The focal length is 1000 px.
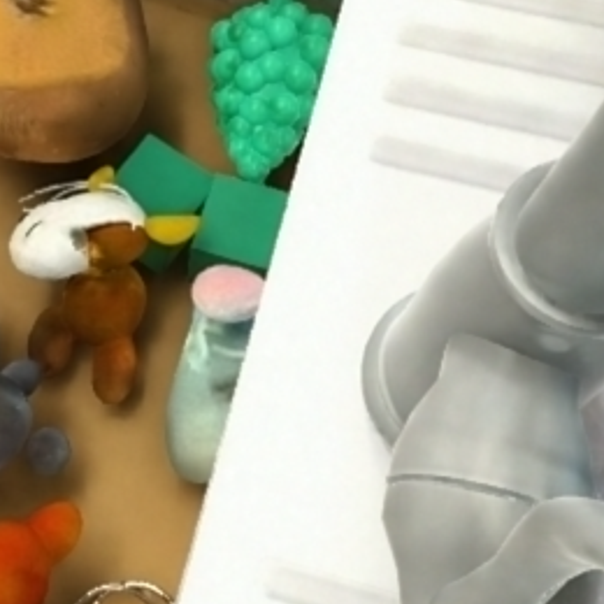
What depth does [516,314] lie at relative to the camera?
0.562 ft

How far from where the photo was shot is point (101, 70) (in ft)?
1.014

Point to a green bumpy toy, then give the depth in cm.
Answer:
[263,84], 34.4 cm

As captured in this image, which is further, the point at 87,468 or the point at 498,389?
the point at 87,468

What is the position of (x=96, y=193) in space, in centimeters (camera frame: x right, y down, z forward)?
(-6.5, -3.4, 31.1)

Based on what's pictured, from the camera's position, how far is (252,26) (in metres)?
0.350

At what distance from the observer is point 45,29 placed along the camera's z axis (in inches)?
12.00

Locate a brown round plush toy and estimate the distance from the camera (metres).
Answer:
(17, 63), 0.299 metres

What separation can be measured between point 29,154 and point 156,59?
0.268 feet

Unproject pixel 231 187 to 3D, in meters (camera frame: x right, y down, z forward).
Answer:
(-0.024, -0.038, 0.334)

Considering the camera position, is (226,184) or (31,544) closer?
(31,544)

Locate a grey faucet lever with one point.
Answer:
[507,491]

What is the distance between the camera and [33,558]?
0.262 meters

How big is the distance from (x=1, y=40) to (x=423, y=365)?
177 millimetres

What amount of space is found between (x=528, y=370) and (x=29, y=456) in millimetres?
168

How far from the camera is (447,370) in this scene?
184 mm

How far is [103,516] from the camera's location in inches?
12.19

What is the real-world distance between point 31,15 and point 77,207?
0.206 feet

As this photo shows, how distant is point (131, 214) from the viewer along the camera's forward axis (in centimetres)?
30.7
